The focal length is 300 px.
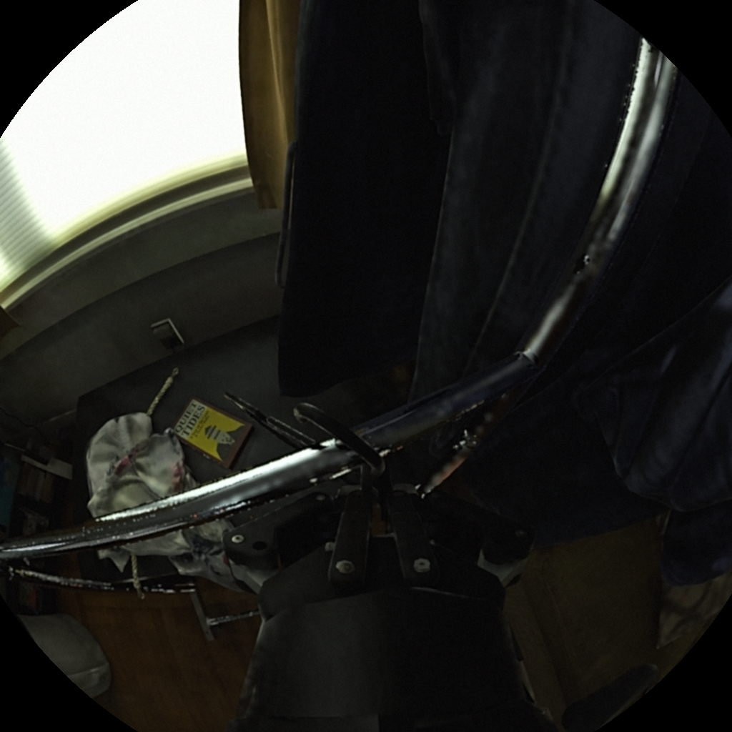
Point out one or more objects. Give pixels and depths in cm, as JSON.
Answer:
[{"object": "yellow book", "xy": [221, 432], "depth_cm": 56.1}, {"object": "black hanger", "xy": [354, 443], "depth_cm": 12.8}, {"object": "metal clothes rack", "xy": [629, 177], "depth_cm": 7.1}]

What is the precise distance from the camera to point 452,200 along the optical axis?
206 mm

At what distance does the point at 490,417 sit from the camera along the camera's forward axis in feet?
0.782

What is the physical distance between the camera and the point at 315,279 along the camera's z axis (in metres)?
0.334

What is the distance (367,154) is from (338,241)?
101 mm

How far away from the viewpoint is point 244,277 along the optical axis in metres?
0.864

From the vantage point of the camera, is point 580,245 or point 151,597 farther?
point 151,597

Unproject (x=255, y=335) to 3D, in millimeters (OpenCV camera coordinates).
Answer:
(-291, -80, 744)

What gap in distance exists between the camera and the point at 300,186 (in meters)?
0.261

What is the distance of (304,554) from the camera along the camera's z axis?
11.9 centimetres

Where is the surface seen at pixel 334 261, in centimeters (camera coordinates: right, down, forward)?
(-3.6, -11.7, 32.1)

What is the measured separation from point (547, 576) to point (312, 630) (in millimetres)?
636

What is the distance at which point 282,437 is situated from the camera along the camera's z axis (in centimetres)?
36.0

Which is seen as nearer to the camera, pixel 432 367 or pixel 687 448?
pixel 687 448

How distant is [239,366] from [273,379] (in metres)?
0.102

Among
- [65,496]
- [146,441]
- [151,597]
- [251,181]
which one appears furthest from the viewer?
[65,496]

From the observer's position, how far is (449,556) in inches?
3.62

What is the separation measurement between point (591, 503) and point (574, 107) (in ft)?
0.973
